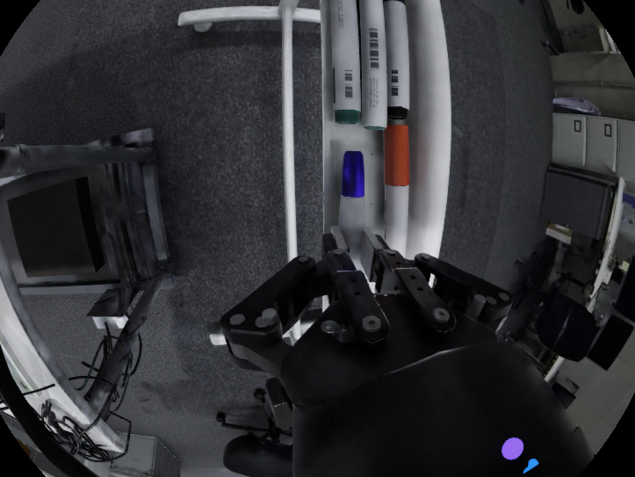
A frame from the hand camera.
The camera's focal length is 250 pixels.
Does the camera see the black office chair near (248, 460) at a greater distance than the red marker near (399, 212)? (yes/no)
Yes.

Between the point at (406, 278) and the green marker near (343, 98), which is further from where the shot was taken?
The green marker near (343, 98).

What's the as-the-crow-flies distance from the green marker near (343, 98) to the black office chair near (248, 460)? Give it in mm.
1619 millimetres.

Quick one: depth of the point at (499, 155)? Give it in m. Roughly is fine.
1.18 metres.

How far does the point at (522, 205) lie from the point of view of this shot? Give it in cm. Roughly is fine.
140 centimetres.

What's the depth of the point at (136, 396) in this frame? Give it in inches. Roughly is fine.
41 inches.

